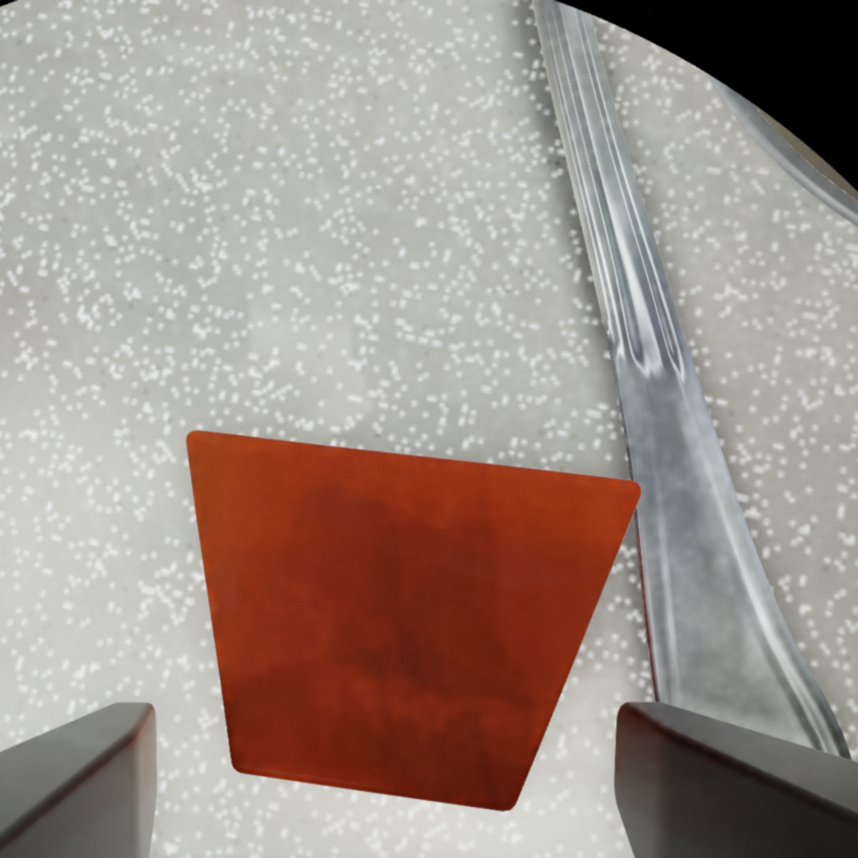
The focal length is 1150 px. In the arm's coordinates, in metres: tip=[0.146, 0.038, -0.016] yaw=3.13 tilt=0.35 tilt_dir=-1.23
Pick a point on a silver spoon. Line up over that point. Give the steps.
Silver spoon: pixel (728, 644)
Spot straight below the gripper: (394, 740)
Gap right in the picture ≈ 0.040 m
Gap up in the picture ≈ 0.011 m
Picture right, in the arm's axes = (cos(yaw), sin(yaw)) = (cos(3.13), sin(3.13)) = (-1.000, 0.012)
Picture up, in the arm's axes = (-sin(yaw), cos(yaw)) = (-0.012, -1.000)
Move = gap right × picture right + gap up × picture up = 0.040 × (-1.000, 0.012) + 0.011 × (-0.012, -1.000) = (-0.040, -0.011) m
New position = tip + move = (0.146, 0.038) + (-0.040, -0.011) = (0.106, 0.027) m
Distance to move = √((-0.040)² + (-0.011)²) = 0.041 m
Already lined up (within 0.02 m)? 0.041 ≥ 0.02, so no
